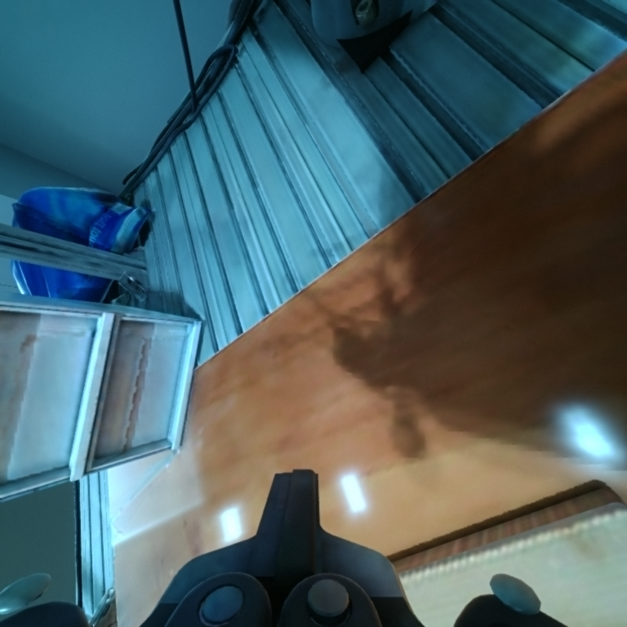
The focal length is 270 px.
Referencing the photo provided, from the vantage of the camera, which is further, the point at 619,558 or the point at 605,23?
the point at 605,23

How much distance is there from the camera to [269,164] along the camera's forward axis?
316mm

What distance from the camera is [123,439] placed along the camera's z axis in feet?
0.963

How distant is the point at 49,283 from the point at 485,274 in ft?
1.992

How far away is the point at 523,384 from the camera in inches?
6.16

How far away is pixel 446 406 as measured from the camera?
177 mm

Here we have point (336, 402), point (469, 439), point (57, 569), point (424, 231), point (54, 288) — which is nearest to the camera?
point (469, 439)

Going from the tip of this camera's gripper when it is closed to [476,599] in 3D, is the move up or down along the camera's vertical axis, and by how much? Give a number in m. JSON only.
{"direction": "up", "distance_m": 0.020}

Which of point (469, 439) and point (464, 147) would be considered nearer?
point (469, 439)

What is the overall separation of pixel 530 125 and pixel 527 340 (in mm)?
138

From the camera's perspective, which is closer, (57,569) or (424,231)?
(424,231)

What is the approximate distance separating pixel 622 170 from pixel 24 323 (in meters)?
0.424

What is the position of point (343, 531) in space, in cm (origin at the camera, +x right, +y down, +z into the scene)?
(2.3, 16.6, 20.5)

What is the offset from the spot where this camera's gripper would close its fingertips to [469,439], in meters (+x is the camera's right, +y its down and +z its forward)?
(0.102, 0.024, 0.093)

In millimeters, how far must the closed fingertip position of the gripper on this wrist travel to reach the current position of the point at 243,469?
229

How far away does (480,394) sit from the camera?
16.8 centimetres

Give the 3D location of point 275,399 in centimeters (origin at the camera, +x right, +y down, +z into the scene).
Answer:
(-3.6, 8.3, 25.8)

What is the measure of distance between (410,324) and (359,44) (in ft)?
0.886

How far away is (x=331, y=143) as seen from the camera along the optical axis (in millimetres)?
267

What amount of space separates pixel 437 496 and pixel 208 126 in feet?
1.707

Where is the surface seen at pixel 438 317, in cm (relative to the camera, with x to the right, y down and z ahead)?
(8.7, 0.3, 18.7)

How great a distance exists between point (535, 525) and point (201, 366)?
320mm

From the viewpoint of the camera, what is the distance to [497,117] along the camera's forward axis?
187 millimetres

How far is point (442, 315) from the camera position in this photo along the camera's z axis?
0.186m

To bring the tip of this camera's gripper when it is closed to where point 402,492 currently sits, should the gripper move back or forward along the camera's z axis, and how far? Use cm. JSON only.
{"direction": "forward", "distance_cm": 11.1}

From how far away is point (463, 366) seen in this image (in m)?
0.175

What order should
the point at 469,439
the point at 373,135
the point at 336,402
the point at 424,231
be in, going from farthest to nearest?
the point at 373,135 → the point at 336,402 → the point at 424,231 → the point at 469,439
